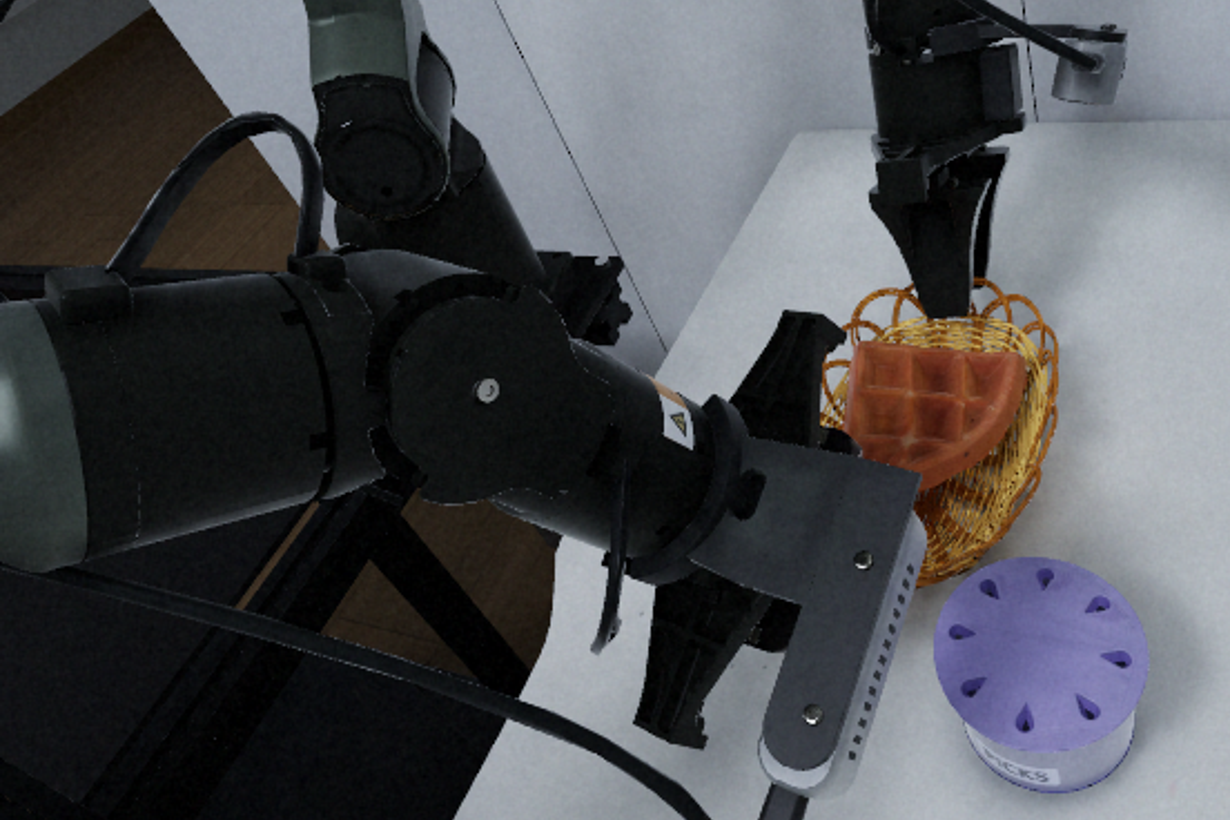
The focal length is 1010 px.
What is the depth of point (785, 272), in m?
0.65
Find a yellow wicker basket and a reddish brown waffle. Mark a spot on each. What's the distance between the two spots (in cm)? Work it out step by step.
Yellow wicker basket: pixel (986, 526), depth ~ 46.2 cm
Reddish brown waffle: pixel (963, 399), depth ~ 46.6 cm
Gap across the image ~ 5.9 cm
Depth gap = 46.6 - 46.2 = 0.4 cm
Total distance = sqrt(gap across the image**2 + depth gap**2) = sqrt(5.9**2 + 0.4**2) = 5.9 cm
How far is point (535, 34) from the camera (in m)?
0.80
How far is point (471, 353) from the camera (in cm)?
24.5
